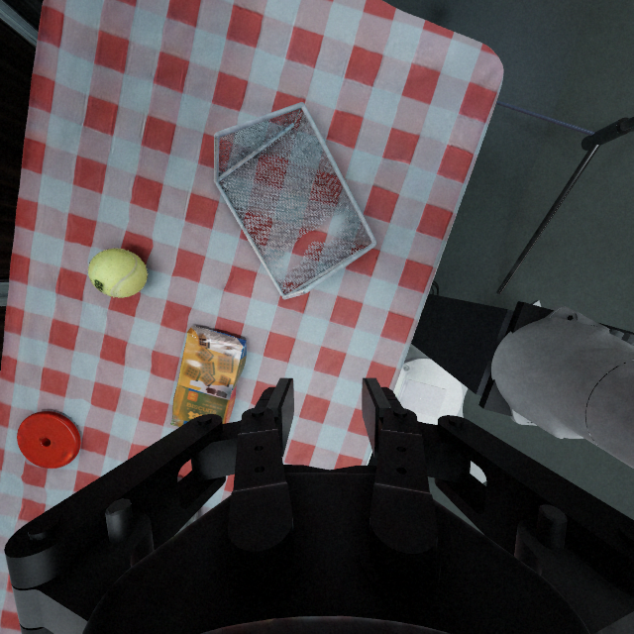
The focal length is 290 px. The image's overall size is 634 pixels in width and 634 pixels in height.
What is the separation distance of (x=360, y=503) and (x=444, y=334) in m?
0.600

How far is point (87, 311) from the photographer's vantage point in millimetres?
440

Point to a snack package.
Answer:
(202, 369)

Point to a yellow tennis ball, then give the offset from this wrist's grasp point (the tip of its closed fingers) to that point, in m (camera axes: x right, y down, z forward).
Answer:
(107, 267), offset (-0.269, -0.105, 0.215)

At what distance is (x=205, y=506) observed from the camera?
1.606 ft

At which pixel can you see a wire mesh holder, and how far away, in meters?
(279,135), 0.392 meters

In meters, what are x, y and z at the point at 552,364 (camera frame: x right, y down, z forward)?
(0.286, 0.057, 0.352)

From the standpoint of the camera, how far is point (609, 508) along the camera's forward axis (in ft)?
0.215

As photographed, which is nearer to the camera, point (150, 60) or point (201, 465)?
point (201, 465)

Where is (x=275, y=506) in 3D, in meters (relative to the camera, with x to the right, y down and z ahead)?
(-0.008, 0.038, 0.058)

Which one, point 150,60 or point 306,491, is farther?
point 150,60

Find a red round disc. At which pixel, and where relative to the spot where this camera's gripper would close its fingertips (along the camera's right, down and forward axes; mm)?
(60, 452), offset (-415, 173, 313)

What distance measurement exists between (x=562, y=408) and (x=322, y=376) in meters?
0.298

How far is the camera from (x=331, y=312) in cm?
43.7

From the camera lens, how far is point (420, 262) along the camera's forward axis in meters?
0.422

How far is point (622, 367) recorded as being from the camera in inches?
11.39

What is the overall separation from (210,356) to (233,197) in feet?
0.751

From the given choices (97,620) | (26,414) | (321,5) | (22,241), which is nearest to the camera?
(97,620)

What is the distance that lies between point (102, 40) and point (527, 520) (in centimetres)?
61.7

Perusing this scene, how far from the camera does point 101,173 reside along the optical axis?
40.9 cm

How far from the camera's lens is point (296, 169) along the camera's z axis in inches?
15.93
